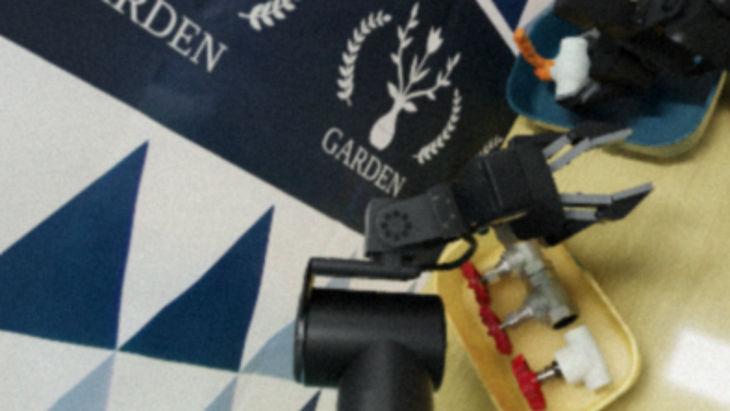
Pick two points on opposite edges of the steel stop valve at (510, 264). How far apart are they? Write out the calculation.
True span ≈ 9.7 cm
Endpoints: (469, 288), (540, 248)
Apparent span = √((540 - 469)² + (288 - 248)²) = 81 px
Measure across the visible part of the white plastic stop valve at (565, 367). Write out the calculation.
True span ≈ 9.5 cm
Endpoints: (520, 390), (600, 351)
Apparent span = √((600 - 520)² + (390 - 351)²) = 89 px
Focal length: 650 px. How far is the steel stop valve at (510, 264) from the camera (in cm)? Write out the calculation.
Distance = focal length · true span / apparent span = 650 · 9.7 / 81 = 77.8 cm
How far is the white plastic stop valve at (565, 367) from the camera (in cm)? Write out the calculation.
Distance = focal length · true span / apparent span = 650 · 9.5 / 89 = 69.4 cm
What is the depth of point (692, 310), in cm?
69.5
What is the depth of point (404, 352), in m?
0.49
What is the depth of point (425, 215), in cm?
50.0
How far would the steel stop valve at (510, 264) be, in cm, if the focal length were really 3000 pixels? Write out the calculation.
Distance = focal length · true span / apparent span = 3000 · 9.7 / 81 = 359.3 cm
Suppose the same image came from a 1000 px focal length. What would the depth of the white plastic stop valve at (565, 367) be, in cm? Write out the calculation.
Distance = focal length · true span / apparent span = 1000 · 9.5 / 89 = 106.7 cm
